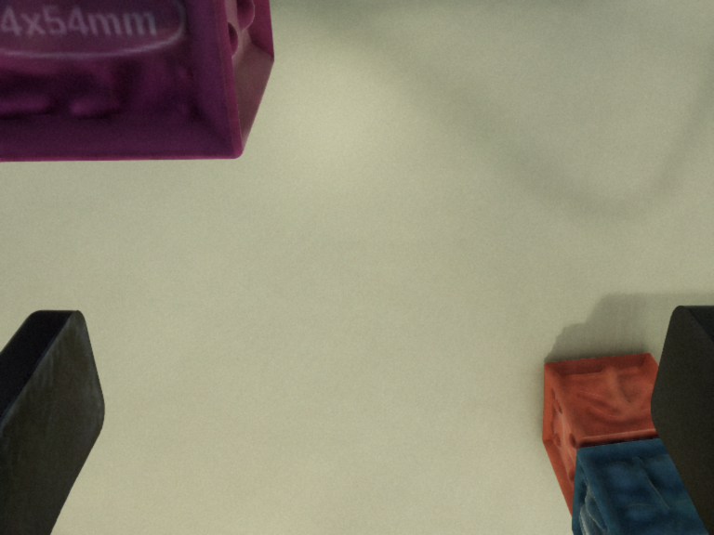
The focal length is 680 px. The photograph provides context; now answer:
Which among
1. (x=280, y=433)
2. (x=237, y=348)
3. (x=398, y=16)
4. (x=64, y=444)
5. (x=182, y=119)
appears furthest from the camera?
(x=280, y=433)

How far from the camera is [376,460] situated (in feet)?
1.248

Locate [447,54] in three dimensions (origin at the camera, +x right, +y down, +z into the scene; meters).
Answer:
(0.036, -0.084, 0.269)

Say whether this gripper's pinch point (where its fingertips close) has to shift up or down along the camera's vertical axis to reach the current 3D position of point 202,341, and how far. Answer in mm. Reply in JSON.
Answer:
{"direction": "down", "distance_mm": 28}

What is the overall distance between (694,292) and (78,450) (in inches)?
12.20

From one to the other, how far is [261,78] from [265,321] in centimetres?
19.8

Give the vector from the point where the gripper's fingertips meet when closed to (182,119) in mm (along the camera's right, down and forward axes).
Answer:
(-33, -33, 2)

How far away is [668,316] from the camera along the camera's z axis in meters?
0.338

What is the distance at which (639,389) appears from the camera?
0.331m

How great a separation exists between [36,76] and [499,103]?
204mm

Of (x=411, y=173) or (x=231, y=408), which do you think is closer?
(x=411, y=173)

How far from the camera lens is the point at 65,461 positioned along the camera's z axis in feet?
0.307

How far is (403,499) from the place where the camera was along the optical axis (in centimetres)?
39.7

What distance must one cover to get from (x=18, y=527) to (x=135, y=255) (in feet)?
0.788

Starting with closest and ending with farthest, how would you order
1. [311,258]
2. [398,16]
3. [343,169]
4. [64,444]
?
[64,444]
[398,16]
[343,169]
[311,258]

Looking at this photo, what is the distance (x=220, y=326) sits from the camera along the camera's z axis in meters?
0.331

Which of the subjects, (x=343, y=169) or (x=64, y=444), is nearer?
(x=64, y=444)

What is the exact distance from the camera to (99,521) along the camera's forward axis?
1.304 ft

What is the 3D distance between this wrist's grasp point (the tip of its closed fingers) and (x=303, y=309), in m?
0.215

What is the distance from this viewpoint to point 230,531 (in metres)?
0.406

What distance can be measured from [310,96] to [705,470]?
21.9cm

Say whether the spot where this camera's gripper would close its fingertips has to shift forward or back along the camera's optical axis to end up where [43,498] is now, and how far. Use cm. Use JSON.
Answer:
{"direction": "back", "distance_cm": 2.8}

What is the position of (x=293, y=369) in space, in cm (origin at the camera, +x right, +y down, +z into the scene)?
(-3.2, 5.2, 34.6)

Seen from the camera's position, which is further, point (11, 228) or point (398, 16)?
point (11, 228)

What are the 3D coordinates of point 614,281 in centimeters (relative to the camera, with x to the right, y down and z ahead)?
(12.4, 0.7, 32.6)

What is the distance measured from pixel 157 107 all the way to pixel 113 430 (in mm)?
287

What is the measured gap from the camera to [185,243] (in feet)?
1.010
